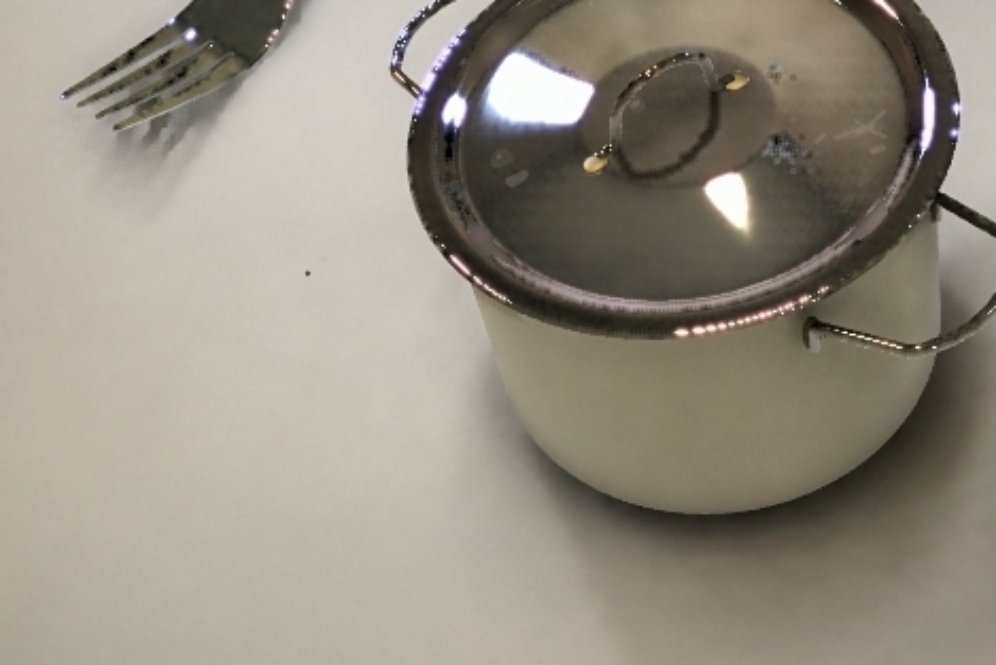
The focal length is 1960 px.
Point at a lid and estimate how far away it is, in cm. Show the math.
Pixel: (542, 137)
Endpoints: (413, 201), (953, 66)
Size in the image = sqrt((953 - 413)^2 + (201 - 66)^2) = 557 px
True size: about 9.9 cm
Distance from the camera = focal length * true size / size in the image = 1960 * 9.9 / 557 = 34.8 cm
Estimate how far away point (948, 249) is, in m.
0.408
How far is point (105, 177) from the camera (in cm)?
46.0
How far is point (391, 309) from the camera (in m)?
0.421
